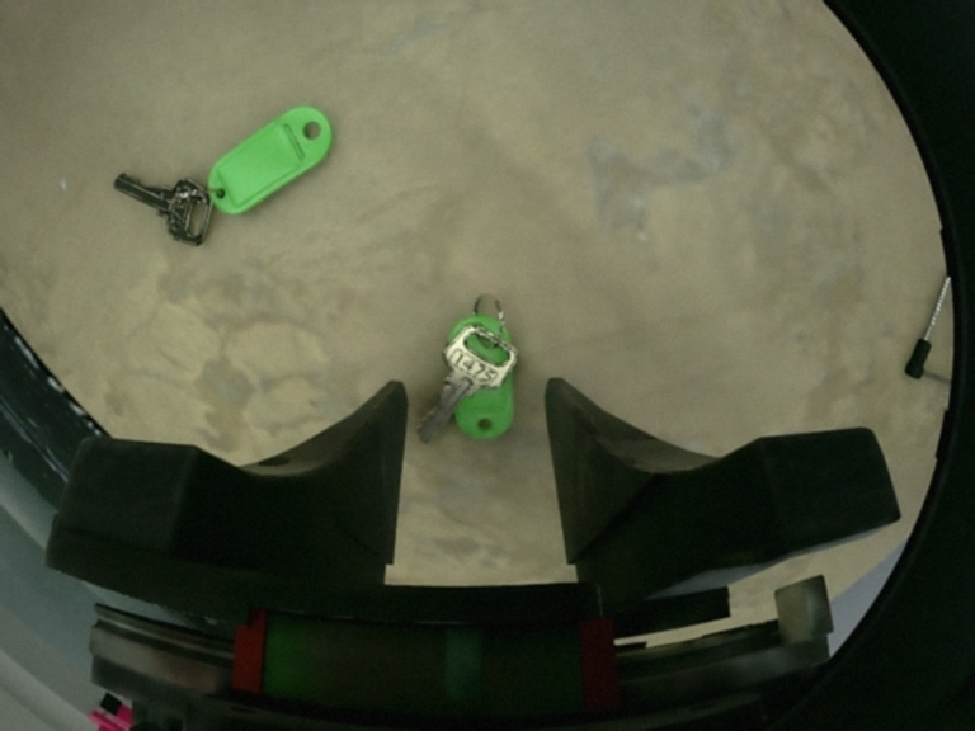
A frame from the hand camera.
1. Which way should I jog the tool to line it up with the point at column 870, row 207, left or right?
Right
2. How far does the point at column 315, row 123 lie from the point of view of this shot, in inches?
5.0 inches
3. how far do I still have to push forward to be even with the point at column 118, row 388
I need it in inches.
0.3 inches
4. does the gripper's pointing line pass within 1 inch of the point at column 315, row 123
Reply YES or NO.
NO
